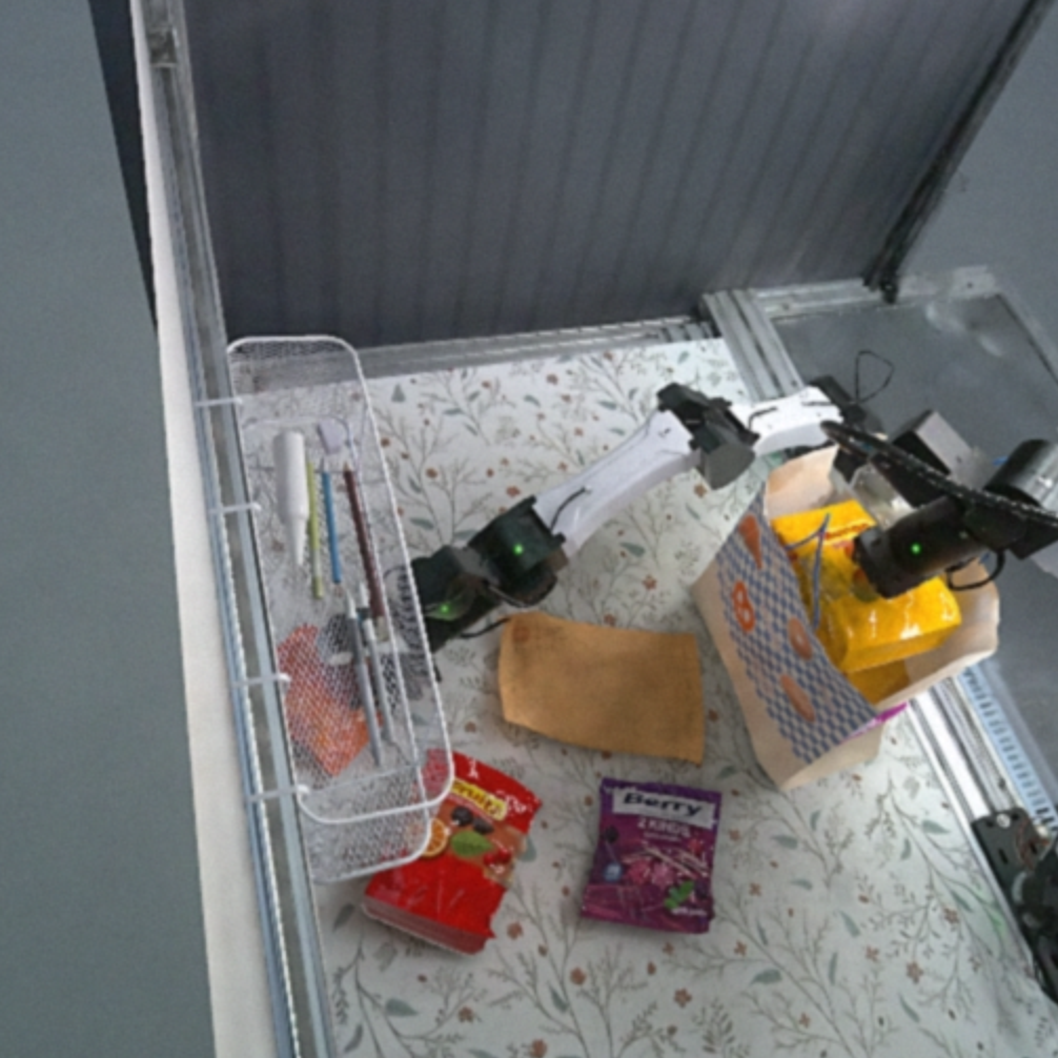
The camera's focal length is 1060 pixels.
For a two-finger grasp, how wide is the purple snack bag at <638, 838>? Measure in m.
0.123 m
Which is farther out, the white bottle at <287, 472> or the purple snack bag at <638, 838>?
the purple snack bag
What's the range from the camera to the paper bag at <772, 644>? Measure in m.
1.085 m
Give me the direct distance from the white mesh basket at <413, 808> to the paper bag at <772, 644>. Measure in m.
0.528 m
